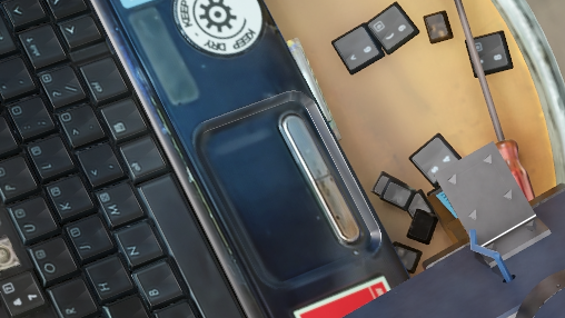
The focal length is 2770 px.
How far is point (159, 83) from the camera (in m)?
1.17
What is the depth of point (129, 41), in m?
1.17
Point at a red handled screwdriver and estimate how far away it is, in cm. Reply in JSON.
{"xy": [522, 175], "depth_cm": 119.6}
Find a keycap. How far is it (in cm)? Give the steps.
Position in the image: (385, 25)
Edges: (381, 12), (404, 44)
Size in pixels = √((404 - 381)² + (44 - 12)²) = 39 px
Real size ≈ 1.8 cm
Distance from the camera = focal length × real size / size in pixels = 2770 × 1.8 / 39 = 127.8 cm
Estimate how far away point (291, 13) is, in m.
1.23
